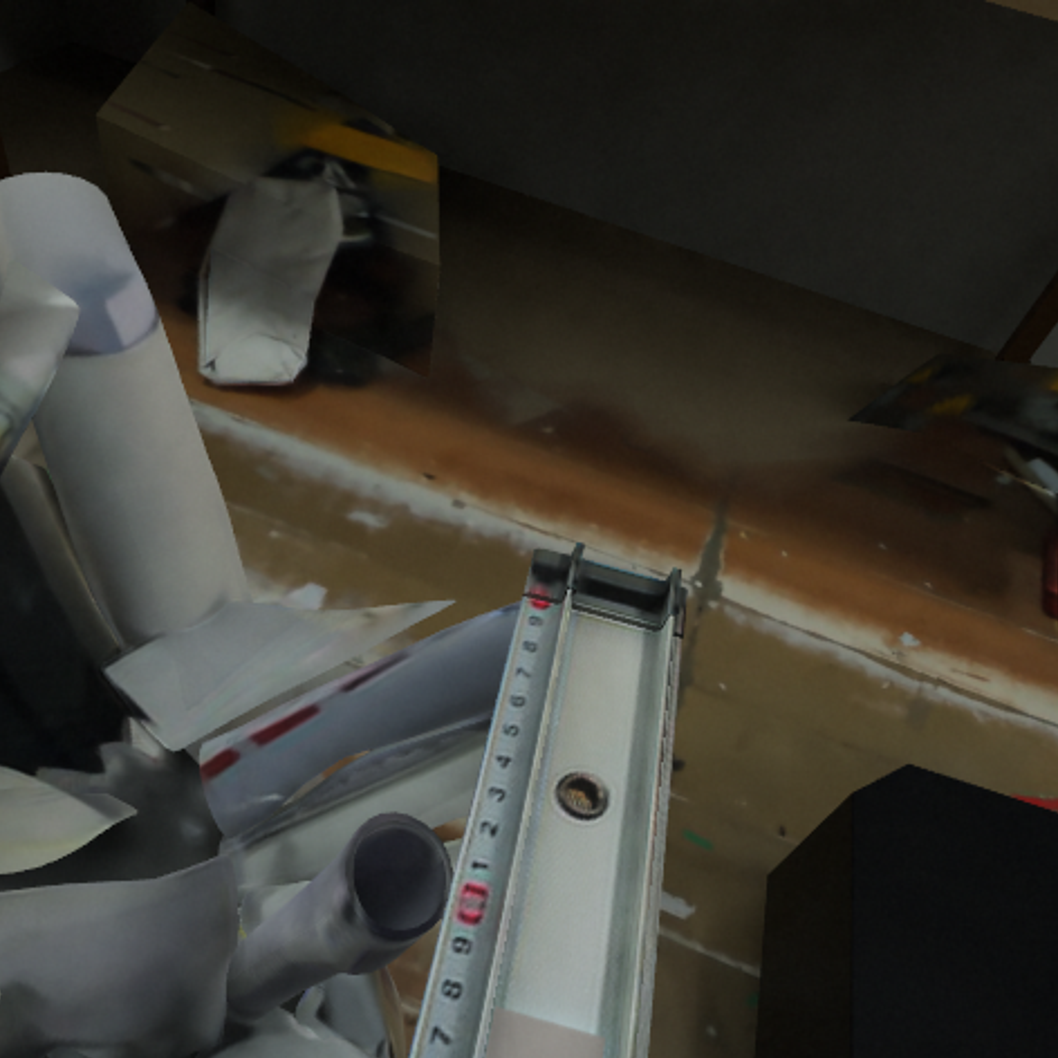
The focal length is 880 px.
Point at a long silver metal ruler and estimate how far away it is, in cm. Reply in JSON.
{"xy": [557, 767], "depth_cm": 23.2}
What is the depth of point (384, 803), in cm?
62.3
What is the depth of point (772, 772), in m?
1.217
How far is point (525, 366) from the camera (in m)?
1.734
